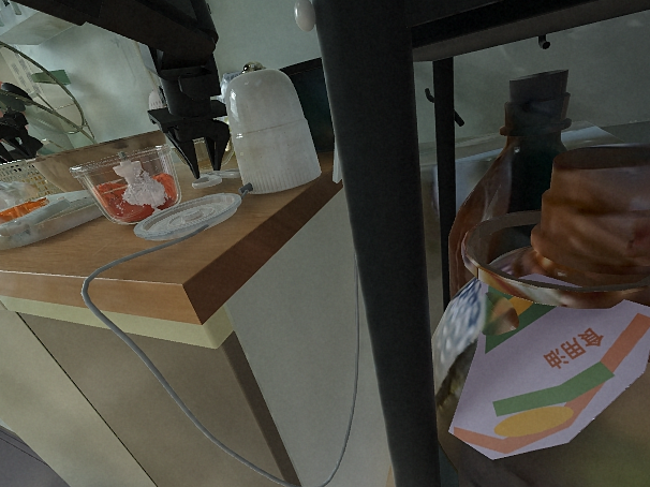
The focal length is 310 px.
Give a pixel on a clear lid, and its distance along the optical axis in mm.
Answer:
(157, 224), 319 mm

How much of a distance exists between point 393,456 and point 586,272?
14.2 cm

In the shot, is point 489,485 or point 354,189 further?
point 489,485

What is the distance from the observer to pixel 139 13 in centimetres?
25.9

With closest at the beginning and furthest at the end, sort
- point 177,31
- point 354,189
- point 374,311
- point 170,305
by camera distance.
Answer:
point 354,189, point 374,311, point 170,305, point 177,31

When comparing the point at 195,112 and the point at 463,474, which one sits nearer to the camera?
the point at 463,474

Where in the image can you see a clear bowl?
(141, 174)

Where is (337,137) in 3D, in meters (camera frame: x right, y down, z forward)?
(0.004, -0.038, 0.113)

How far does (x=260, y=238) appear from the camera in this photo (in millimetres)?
265

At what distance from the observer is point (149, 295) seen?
215 millimetres

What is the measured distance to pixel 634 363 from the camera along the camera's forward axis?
0.105 m

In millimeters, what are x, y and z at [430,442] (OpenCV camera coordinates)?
(58, 109, 168)

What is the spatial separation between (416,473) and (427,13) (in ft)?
0.711

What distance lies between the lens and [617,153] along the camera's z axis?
0.443ft

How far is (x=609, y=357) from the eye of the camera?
112mm

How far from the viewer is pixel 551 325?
13.5cm

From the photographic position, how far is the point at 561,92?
0.244 metres

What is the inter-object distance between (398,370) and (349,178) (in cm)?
9.2

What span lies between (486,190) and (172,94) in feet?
1.278
